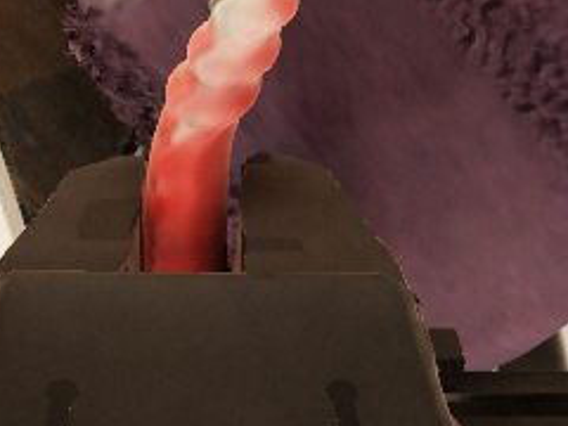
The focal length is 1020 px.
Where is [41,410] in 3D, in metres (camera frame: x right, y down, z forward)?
(-0.014, 0.011, 0.057)

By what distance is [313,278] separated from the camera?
0.070m

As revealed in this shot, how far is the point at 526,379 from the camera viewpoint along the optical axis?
10.8 centimetres

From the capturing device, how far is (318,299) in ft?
0.220

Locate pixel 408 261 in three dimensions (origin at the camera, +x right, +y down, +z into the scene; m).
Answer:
(0.019, 0.007, 0.160)

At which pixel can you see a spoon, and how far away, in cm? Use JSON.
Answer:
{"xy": [249, 29], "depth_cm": 10.9}

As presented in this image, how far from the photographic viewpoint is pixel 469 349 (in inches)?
6.33

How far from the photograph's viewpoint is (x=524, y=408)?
0.355ft

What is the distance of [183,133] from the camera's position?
116 mm

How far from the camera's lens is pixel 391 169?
0.155m

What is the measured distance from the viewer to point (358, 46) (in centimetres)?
15.0

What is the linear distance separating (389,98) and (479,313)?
0.115ft
